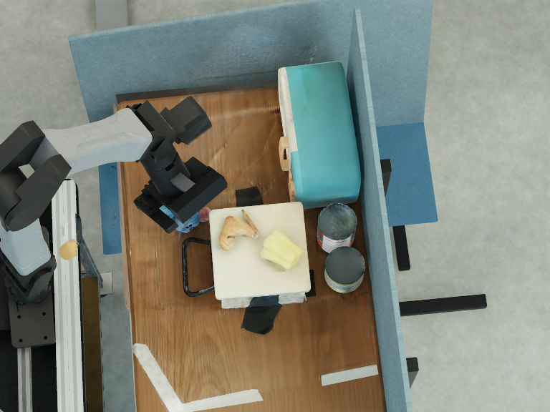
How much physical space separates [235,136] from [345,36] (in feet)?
0.835

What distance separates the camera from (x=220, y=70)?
7.441 ft

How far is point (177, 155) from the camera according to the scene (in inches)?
79.79

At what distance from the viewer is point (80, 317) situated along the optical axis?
7.094 ft

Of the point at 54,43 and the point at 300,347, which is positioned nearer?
the point at 300,347

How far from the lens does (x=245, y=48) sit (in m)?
2.231

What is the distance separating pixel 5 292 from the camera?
2.140 m

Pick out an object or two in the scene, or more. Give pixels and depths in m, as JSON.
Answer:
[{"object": "short tin can", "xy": [349, 274], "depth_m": 2.103}, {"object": "toy chicken wing", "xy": [249, 229], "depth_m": 2.060}, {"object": "cylindrical metal container", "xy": [338, 227], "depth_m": 2.103}]

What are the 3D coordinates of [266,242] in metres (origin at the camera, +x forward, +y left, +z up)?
(2.027, 0.014, -0.056)

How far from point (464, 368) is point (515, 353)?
0.379 ft

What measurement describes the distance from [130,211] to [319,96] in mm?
377

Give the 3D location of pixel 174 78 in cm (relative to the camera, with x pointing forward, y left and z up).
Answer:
(226.8, 17.4, 22.2)

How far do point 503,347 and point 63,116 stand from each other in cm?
110.4

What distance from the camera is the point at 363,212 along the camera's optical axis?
2169mm

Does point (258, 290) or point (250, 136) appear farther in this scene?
point (250, 136)

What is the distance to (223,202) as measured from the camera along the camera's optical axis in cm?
220.0

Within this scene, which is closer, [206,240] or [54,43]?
[206,240]

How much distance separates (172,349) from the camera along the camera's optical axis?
2.117 meters
